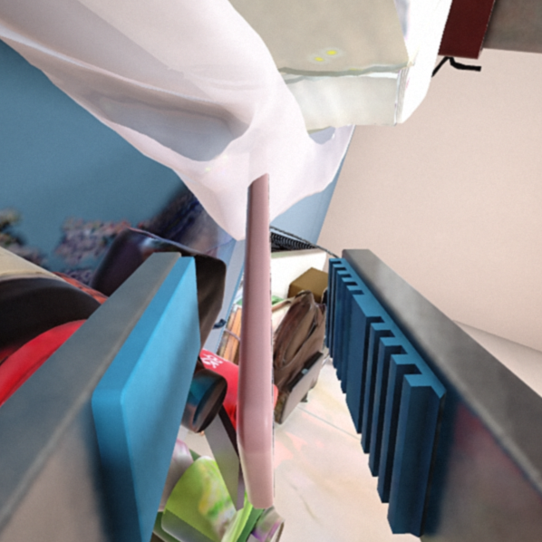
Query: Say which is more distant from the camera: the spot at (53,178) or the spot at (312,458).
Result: It would be the spot at (312,458).
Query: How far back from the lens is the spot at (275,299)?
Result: Depth: 0.710 metres.
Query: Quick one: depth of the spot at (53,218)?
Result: It's 0.176 metres away.
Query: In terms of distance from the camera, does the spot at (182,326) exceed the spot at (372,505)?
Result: No
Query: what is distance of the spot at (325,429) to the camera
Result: Close to 0.659 metres.
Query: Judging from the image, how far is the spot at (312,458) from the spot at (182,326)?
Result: Best guess: 0.570 metres.
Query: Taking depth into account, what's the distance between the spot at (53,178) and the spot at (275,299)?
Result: Roughly 0.558 metres in a straight line.
